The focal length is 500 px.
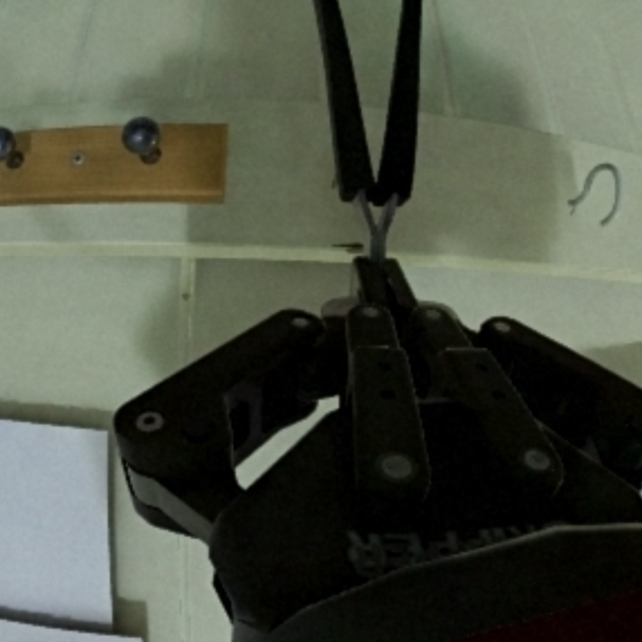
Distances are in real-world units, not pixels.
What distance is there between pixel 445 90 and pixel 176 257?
8.29 inches

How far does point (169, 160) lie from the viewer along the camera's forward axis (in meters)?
0.238

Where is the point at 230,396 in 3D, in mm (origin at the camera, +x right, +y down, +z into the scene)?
(-19, 15, 100)

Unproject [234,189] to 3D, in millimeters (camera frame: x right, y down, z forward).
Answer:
(-45, -70, 254)

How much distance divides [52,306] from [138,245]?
0.215 feet

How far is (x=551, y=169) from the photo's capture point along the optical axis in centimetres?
28.4

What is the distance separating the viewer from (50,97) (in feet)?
0.887

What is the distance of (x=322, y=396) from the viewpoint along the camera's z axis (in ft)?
0.418

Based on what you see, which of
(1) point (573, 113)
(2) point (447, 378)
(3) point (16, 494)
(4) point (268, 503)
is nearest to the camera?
(4) point (268, 503)

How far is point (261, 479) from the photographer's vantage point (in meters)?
0.082

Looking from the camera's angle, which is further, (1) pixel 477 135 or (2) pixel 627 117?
(2) pixel 627 117

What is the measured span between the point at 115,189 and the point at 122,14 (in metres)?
0.165

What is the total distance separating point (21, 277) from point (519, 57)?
0.380 m

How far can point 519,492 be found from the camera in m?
0.076

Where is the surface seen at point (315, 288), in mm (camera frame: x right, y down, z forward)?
(-3, -18, 275)

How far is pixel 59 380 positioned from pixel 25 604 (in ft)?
0.442

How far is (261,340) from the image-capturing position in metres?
0.112

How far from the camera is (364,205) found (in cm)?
16.1

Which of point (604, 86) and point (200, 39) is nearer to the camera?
point (200, 39)

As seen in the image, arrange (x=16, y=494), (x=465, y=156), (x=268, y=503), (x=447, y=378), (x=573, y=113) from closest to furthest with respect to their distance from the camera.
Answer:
(x=268, y=503) < (x=447, y=378) < (x=16, y=494) < (x=465, y=156) < (x=573, y=113)

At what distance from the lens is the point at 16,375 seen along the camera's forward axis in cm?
24.5

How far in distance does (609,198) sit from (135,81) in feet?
1.052

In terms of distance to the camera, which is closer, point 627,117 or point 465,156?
point 465,156
